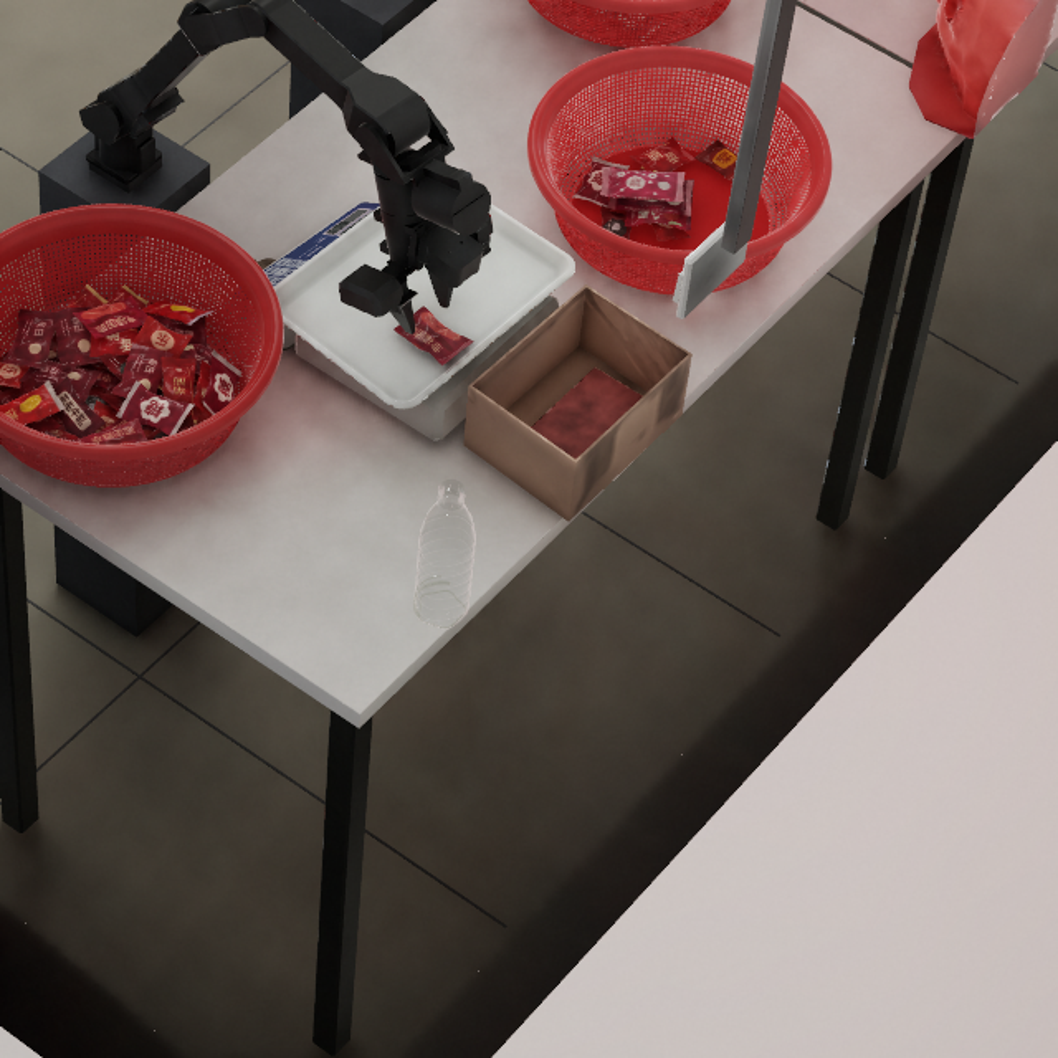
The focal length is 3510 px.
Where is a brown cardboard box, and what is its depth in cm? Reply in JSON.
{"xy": [561, 367], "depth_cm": 390.5}
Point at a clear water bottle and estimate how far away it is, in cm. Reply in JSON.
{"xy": [452, 602], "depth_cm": 361.9}
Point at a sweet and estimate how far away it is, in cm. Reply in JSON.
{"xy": [104, 326], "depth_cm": 383.3}
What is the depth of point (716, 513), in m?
4.793
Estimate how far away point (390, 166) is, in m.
3.602
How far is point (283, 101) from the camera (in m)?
5.249
